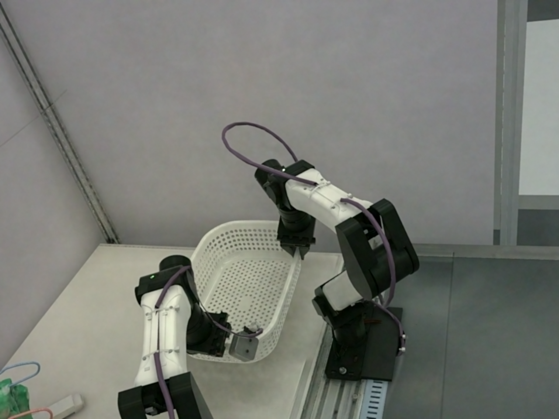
depth to the clothes rack at (59, 409) - 45.1 in
dist the clothes rack at (59, 409) to the white plastic basket at (235, 259) - 19.2 in
camera range to the white plastic basket at (235, 259) - 53.0 in
distance the point at (32, 51) to the point at (243, 360) - 35.0 in
farther of the point at (243, 360) and the point at (181, 379) - The point at (243, 360)
range the point at (181, 379) to the point at (65, 1) - 36.0 in
